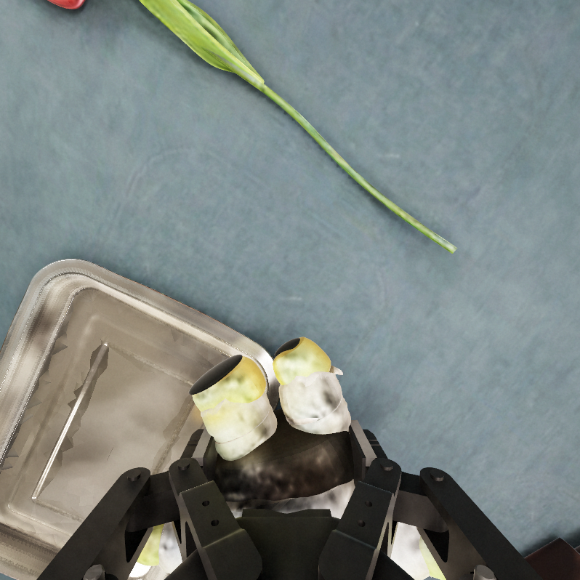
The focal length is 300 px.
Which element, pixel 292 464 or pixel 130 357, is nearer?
pixel 292 464

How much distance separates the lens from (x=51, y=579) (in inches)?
2.88

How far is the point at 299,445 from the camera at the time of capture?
0.140m

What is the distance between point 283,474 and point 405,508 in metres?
0.052

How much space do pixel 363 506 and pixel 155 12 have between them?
268mm

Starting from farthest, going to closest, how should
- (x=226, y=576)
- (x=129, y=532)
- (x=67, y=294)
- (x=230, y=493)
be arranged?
(x=67, y=294)
(x=230, y=493)
(x=129, y=532)
(x=226, y=576)

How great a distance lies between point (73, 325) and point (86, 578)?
0.595 feet

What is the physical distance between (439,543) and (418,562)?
3.9 cm

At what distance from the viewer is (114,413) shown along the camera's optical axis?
0.723ft

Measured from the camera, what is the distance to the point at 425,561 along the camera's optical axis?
5.27 inches

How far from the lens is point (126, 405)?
0.723 feet

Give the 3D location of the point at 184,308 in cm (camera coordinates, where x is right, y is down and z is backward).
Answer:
(-7.2, 1.5, -19.9)

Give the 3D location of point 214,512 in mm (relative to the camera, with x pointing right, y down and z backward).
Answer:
(-25, 72, -92)

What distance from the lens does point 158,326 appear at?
217 mm

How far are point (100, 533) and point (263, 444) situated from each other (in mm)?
73

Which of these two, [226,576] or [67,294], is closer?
[226,576]

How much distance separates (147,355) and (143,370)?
13 millimetres

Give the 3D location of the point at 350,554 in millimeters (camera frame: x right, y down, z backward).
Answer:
(16, 71, -77)

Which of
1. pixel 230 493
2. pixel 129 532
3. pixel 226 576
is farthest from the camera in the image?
pixel 230 493

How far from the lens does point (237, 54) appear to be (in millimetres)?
201

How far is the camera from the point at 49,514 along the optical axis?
0.222 metres

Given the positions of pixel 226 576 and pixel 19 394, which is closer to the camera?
pixel 226 576

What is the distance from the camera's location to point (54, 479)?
0.221 metres
